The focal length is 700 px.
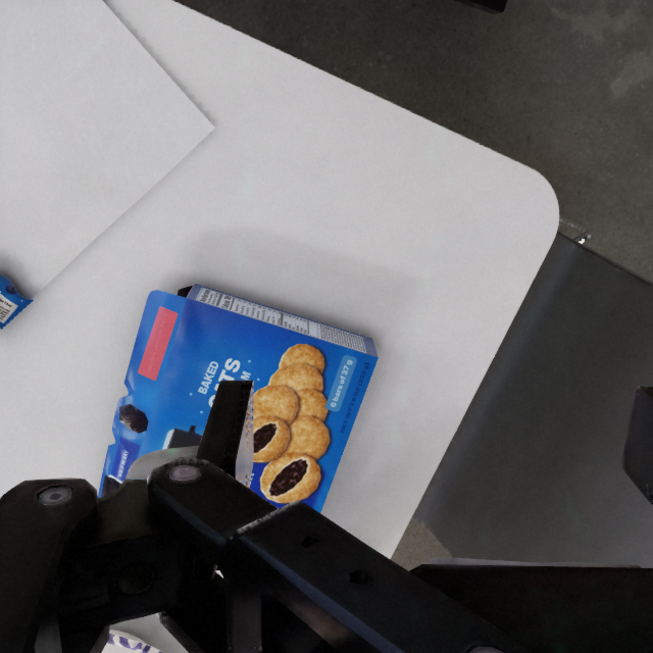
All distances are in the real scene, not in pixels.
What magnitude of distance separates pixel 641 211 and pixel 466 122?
39.8cm

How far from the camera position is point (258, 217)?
1.663ft

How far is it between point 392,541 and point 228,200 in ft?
1.061

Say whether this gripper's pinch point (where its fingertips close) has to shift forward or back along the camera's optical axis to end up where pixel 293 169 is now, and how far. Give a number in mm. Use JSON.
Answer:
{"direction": "forward", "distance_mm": 329}

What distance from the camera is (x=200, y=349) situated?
0.488m

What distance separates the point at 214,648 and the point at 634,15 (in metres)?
1.398

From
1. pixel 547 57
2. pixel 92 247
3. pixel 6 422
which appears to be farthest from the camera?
pixel 547 57

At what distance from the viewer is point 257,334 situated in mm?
490

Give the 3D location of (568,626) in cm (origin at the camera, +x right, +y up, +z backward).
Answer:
(2.9, -3.6, -8.4)

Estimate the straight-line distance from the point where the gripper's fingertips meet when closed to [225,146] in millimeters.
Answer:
363

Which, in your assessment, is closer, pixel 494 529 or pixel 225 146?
pixel 225 146

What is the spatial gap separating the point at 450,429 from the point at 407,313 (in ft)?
0.358

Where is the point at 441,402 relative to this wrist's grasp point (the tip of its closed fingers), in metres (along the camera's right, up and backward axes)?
(0.068, -0.045, -0.400)

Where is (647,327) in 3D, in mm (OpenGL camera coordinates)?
(343, -1, -744)

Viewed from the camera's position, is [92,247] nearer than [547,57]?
Yes

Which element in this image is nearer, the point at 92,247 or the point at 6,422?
the point at 92,247

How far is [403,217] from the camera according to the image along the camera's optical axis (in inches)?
20.46

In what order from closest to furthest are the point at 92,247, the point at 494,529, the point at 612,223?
the point at 92,247 < the point at 494,529 < the point at 612,223

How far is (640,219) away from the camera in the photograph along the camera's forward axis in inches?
53.41

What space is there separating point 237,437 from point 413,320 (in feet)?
1.405

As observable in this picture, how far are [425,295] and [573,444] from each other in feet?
1.160

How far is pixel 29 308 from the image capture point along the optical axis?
19.97 inches

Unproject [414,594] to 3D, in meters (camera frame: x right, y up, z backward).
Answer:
(0.010, -0.030, -0.079)

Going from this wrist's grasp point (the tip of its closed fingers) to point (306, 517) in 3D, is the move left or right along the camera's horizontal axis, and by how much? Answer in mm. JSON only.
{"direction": "left", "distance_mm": 28}

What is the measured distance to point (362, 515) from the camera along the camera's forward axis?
59.4 centimetres

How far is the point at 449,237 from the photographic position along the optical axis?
52.8 centimetres

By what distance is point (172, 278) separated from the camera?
0.513 m
